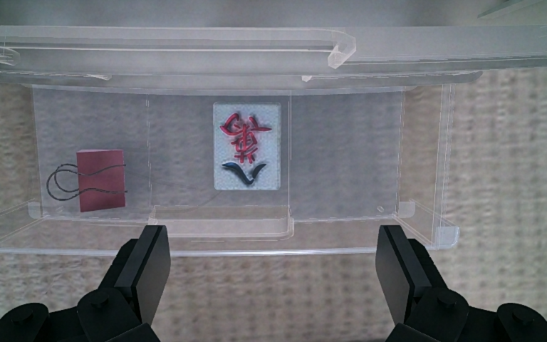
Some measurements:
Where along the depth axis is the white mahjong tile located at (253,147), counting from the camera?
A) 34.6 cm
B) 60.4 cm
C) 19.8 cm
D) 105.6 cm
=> C) 19.8 cm
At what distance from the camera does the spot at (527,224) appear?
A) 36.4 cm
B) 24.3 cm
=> B) 24.3 cm
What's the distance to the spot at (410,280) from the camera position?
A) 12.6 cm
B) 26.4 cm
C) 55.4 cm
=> A) 12.6 cm
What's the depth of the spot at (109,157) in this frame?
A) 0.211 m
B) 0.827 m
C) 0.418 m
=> A) 0.211 m
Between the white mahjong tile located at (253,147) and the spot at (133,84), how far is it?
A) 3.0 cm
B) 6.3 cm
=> B) 6.3 cm
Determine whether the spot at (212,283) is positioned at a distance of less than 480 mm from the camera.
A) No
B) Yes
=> B) Yes
